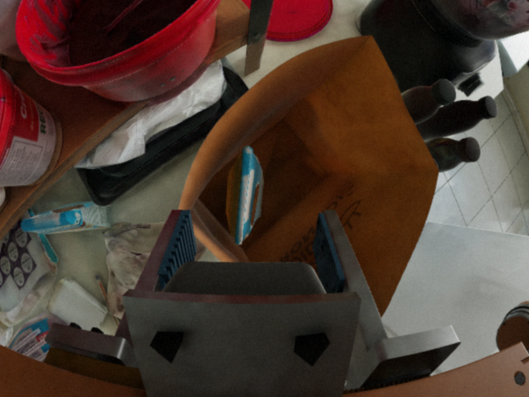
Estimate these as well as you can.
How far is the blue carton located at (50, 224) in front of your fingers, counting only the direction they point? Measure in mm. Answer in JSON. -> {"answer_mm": 118}
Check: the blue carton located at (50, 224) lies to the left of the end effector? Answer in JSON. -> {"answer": true}
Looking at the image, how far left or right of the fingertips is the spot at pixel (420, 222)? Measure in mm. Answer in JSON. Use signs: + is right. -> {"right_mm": 121}
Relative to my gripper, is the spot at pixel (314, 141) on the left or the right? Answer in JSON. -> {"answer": "right"}
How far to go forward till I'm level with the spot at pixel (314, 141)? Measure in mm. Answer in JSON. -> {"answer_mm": 264}
